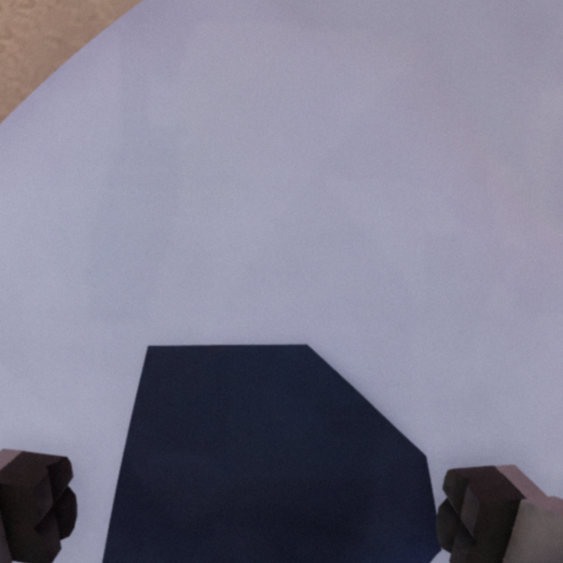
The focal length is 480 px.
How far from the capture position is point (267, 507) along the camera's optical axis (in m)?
0.11

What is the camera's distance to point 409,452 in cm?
10.8

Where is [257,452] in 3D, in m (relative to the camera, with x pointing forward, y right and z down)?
(0.108, -0.006, 0.040)

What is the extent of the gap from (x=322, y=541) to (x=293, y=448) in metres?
0.03

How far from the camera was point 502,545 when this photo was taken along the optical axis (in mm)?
71

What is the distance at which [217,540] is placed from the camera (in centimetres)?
10.9

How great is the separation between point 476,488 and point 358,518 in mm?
43

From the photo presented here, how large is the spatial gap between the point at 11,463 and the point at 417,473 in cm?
9.3

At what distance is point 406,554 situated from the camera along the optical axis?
0.361 ft

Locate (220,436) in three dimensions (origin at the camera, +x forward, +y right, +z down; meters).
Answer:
(0.108, -0.014, 0.037)

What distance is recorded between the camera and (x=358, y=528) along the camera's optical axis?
10.9 centimetres

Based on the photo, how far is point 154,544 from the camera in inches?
4.31

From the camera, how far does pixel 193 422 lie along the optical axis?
10.7 centimetres

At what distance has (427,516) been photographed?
109 millimetres

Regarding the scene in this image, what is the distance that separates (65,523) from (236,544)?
4.8cm

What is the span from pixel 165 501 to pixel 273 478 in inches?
1.13

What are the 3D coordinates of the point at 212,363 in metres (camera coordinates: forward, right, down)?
(0.106, -0.016, 0.019)
